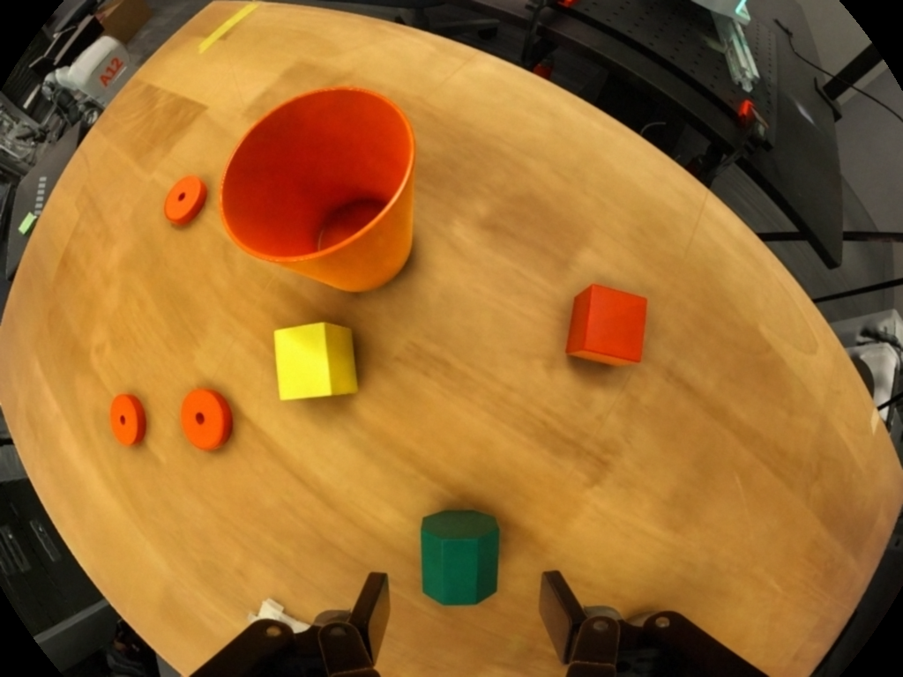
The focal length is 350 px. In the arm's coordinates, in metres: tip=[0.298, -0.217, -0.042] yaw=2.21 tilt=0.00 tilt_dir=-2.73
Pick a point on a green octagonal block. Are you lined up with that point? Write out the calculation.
Green octagonal block: at (449, 555)
Where the gripper would land: (463, 570)
Offset right in the image ≈ -0.006 m
Offset up in the image ≈ 0.008 m
Image right, in the arm's axes = (cos(yaw), sin(yaw)) = (cos(2.21), sin(2.21)) = (-0.597, 0.803)
Image up, in the arm's axes = (-sin(yaw), cos(yaw)) = (-0.803, -0.597)
Move = offset right × image right + offset up × image up = -0.006 × (-0.597, 0.803) + 0.008 × (-0.803, -0.597) = (-0.003, -0.010) m
Target = tip + move = (0.298, -0.217) + (-0.003, -0.010) = (0.295, -0.227) m
Distance to move = √((-0.003)² + (-0.010)²) = 0.010 m
Lined up (within 0.02 m)? 0.010 < 0.02, so yes
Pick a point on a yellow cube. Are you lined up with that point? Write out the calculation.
Yellow cube: at (328, 358)
Where the gripper would land: (463, 570)
Offset right in the image ≈ -0.062 m
Offset up in the image ≈ 0.096 m
Image right, in the arm's axes = (cos(yaw), sin(yaw)) = (cos(2.21), sin(2.21)) = (-0.597, 0.803)
Image up, in the arm's axes = (-sin(yaw), cos(yaw)) = (-0.803, -0.597)
Move = offset right × image right + offset up × image up = -0.062 × (-0.597, 0.803) + 0.096 × (-0.803, -0.597) = (-0.040, -0.107) m
Target = tip + move = (0.298, -0.217) + (-0.040, -0.107) = (0.258, -0.324) m
Distance to move = √((-0.040)² + (-0.107)²) = 0.114 m
Lined up (within 0.02 m)? 0.114 ≥ 0.02, so no
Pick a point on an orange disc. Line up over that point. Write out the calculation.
Orange disc: at (197, 417)
Where the gripper would land: (463, 570)
Offset right in the image ≈ -0.157 m
Offset up in the image ≈ 0.060 m
Image right, in the arm's axes = (cos(yaw), sin(yaw)) = (cos(2.21), sin(2.21)) = (-0.597, 0.803)
Image up, in the arm's axes = (-sin(yaw), cos(yaw)) = (-0.803, -0.597)
Move = offset right × image right + offset up × image up = -0.157 × (-0.597, 0.803) + 0.060 × (-0.803, -0.597) = (0.046, -0.162) m
Target = tip + move = (0.298, -0.217) + (0.046, -0.162) = (0.344, -0.379) m
Distance to move = √(0.046² + (-0.162)²) = 0.168 m
Already lined up (within 0.02 m)? 0.168 ≥ 0.02, so no
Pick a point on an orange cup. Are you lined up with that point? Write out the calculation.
Orange cup: at (313, 170)
Where the gripper would land: (463, 570)
Offset right in the image ≈ -0.074 m
Offset up in the image ≈ 0.187 m
Image right, in the arm's axes = (cos(yaw), sin(yaw)) = (cos(2.21), sin(2.21)) = (-0.597, 0.803)
Image up, in the arm's axes = (-sin(yaw), cos(yaw)) = (-0.803, -0.597)
Move = offset right × image right + offset up × image up = -0.074 × (-0.597, 0.803) + 0.187 × (-0.803, -0.597) = (-0.106, -0.171) m
Target = tip + move = (0.298, -0.217) + (-0.106, -0.171) = (0.192, -0.388) m
Distance to move = √((-0.106)² + (-0.171)²) = 0.201 m
Lined up (within 0.02 m)? 0.201 ≥ 0.02, so no
